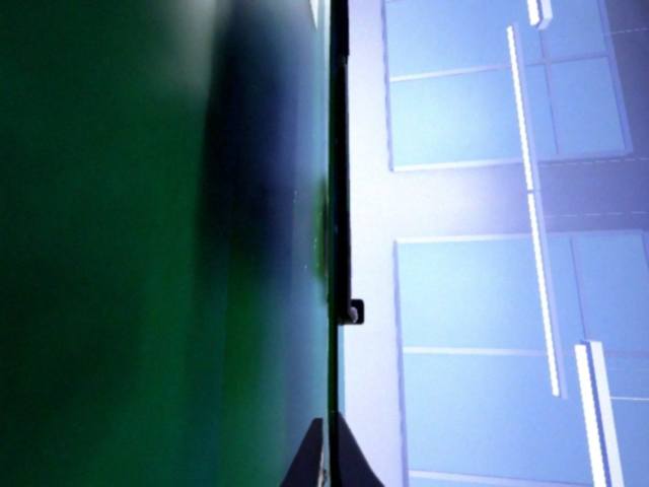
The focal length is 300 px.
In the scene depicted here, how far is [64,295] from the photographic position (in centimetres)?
9.7

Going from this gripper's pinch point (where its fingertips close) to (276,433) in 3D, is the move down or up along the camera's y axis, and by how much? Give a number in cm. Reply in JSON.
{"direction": "down", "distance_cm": 12.3}

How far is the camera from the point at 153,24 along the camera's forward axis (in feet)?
0.466

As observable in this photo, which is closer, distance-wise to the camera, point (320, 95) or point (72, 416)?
point (72, 416)

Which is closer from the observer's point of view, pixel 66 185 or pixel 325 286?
pixel 66 185

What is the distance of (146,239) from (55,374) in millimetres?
58

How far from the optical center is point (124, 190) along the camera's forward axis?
122 millimetres

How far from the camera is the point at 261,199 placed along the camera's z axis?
0.895 ft

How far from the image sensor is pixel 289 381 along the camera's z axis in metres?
0.339

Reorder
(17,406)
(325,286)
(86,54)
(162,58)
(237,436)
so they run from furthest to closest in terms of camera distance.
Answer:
(325,286) → (237,436) → (162,58) → (86,54) → (17,406)

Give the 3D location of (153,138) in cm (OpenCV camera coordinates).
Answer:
(-8.0, -4.9, 13.9)

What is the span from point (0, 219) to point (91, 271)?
0.031 meters

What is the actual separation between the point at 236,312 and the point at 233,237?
55 millimetres

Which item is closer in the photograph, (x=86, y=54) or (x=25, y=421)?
(x=25, y=421)

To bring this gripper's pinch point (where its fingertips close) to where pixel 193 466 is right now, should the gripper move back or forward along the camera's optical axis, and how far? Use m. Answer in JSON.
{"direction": "forward", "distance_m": 0.061}

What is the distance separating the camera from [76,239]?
0.333 feet

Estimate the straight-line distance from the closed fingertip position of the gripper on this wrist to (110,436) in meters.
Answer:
0.082

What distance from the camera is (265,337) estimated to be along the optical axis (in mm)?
271

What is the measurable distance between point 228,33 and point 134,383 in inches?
9.11

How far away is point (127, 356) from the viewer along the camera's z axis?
0.120 m

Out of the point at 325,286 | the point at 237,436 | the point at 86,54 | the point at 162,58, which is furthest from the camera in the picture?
the point at 325,286

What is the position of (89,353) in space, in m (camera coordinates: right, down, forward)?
(-0.082, 0.039, 0.105)

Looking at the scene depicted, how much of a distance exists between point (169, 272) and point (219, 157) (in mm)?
88

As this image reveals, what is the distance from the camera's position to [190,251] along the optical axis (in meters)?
0.164

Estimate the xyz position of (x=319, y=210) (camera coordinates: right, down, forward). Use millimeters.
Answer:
(-9, -63, 570)

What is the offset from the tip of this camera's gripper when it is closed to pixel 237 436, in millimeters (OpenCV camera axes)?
(-63, 75, 114)
